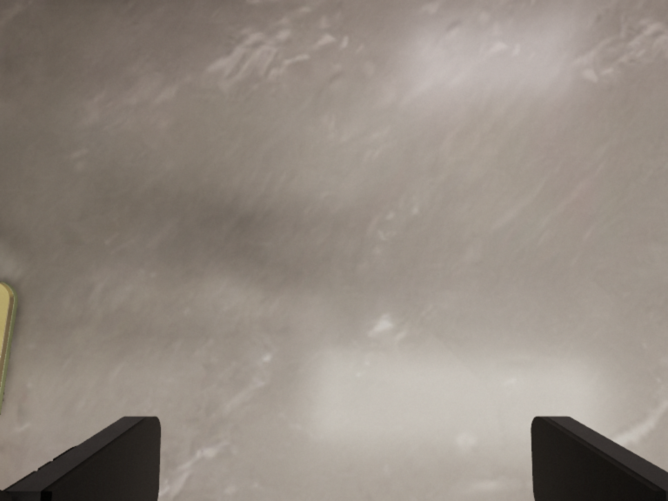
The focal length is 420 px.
Is the gripper to the left of the spot at pixel column 660, row 86 in the image? Return a boolean.
true

Where's the spot at pixel column 181, row 191 relative to you, gripper frame, all three ways (mm)?
left by 84 mm; up by 89 mm; forward by 114 mm

Left/right offset of the spot at pixel column 166, row 187 with respect to the end effector (mm)?
left by 92 mm

What's the camera's distance to the spot at pixel column 660, row 86 (mm)?
232 mm

How far in the gripper's pointing direction does the spot at pixel column 166, row 187 lie beyond the fingertips (mm)?
114 mm

